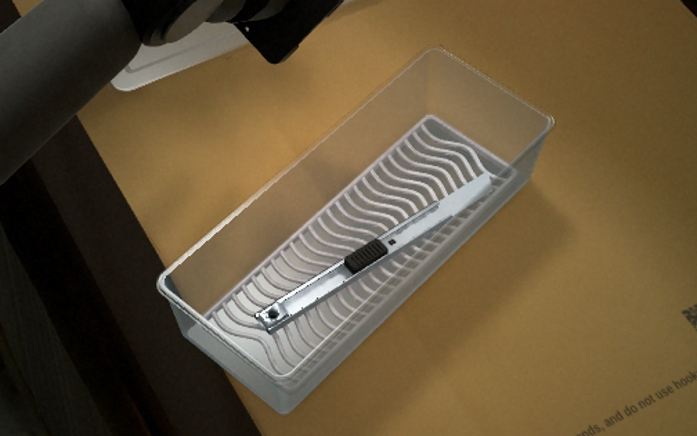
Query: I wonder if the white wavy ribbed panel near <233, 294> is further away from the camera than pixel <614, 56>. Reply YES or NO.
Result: NO.
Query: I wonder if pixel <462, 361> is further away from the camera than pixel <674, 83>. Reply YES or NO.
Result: NO.
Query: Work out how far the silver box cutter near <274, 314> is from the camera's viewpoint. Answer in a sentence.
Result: It's 95.0 centimeters away.
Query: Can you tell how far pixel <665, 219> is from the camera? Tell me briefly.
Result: 101.4 centimeters.
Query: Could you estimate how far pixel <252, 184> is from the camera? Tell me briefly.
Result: 103.1 centimeters, roughly.
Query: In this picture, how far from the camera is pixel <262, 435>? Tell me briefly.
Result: Around 91.1 centimeters.
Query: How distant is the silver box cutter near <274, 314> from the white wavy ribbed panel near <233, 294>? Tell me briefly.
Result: About 3.4 centimeters.
